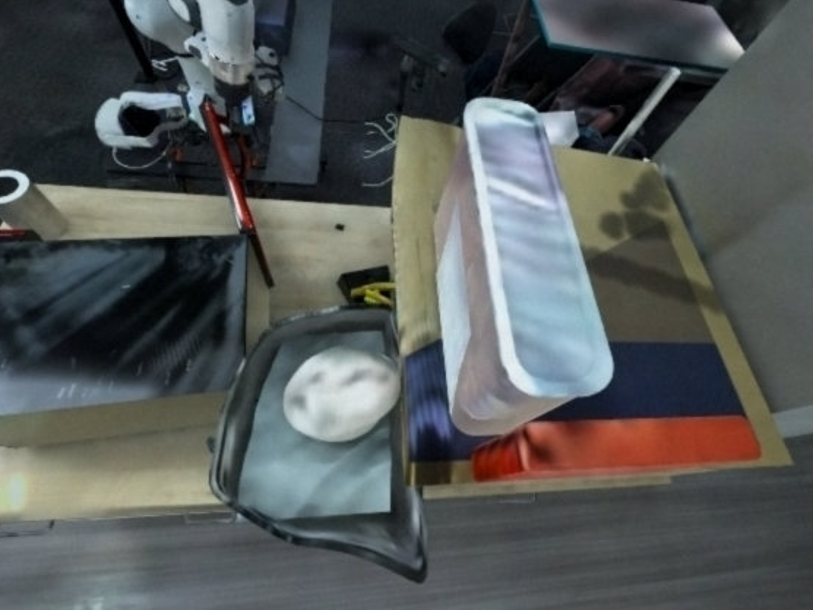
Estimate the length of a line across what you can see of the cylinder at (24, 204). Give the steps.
True span ≈ 10.7 cm
Edge pixels: (5, 223), (39, 190)
Span in the image = √((39 − 5)² + (223 − 190)²) = 47 px
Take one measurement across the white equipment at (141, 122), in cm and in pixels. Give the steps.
True span ≈ 15.6 cm
Edge pixels: (140, 148), (143, 92)
Span in the image = √((143 − 140)² + (148 − 92)²) = 56 px
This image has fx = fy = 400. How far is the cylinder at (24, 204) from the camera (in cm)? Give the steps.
Depth = focal length × true span / span in the image = 400 × 10.7 / 47 = 91.1 cm
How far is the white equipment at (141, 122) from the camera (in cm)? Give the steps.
Depth = focal length × true span / span in the image = 400 × 15.6 / 56 = 111.4 cm
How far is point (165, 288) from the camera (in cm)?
72.4
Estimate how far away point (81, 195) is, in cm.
110.3
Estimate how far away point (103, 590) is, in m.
1.372
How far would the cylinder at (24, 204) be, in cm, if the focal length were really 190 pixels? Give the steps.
Depth = focal length × true span / span in the image = 190 × 10.7 / 47 = 43.3 cm
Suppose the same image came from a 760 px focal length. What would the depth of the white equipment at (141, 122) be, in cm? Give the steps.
Depth = focal length × true span / span in the image = 760 × 15.6 / 56 = 211.7 cm
